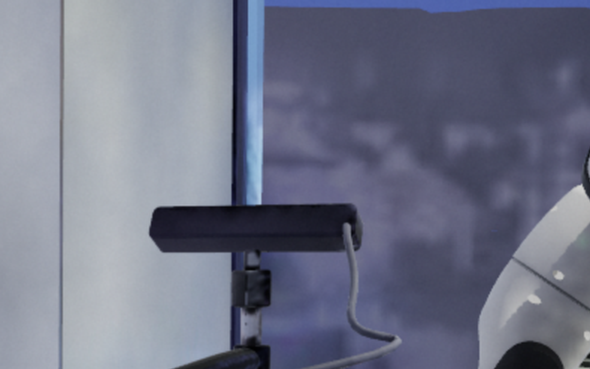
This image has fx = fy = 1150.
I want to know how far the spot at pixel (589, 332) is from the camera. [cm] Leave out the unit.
105.3
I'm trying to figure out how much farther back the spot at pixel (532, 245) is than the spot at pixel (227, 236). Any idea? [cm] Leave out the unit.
14.7
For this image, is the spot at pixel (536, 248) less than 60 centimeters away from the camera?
nope
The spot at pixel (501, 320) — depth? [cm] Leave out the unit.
105.3
